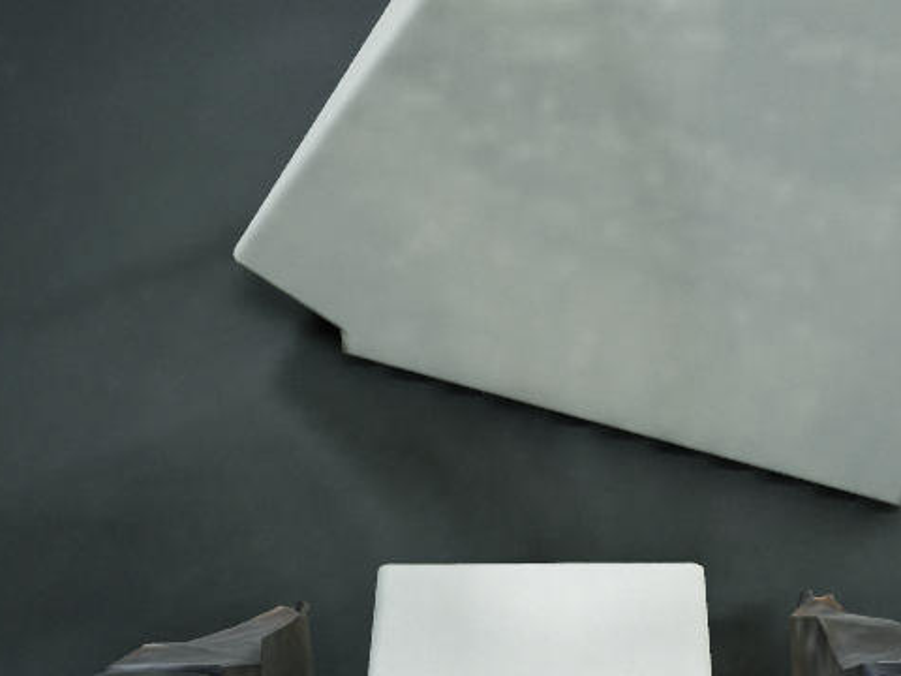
Prompt: what in-plane offset gets the end effector aligned with the spot at (15, 280) in the wrist cam view
Response: left by 9.3 cm / up by 2.6 cm

Prompt: Test item: indicate whether the spot at (51, 571) is located left or right of the gripper.
Response: left

Prompt: From the fingertips, how far forward (along the gripper axis) is the spot at (51, 571)?
Response: 2.2 cm

